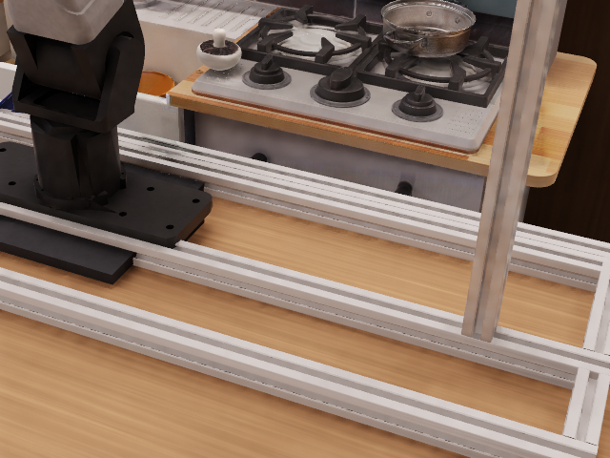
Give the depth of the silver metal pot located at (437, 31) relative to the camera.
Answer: Estimated at 99.9 cm.
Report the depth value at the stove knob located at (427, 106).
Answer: Looks like 86.3 cm.
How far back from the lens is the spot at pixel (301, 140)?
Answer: Maybe 91.2 cm.
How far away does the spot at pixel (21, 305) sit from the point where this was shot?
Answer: It's 62.6 cm away.
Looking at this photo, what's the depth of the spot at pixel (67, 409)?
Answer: Estimated at 55.5 cm.
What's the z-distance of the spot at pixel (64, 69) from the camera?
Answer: It's roughly 64.9 cm from the lens.
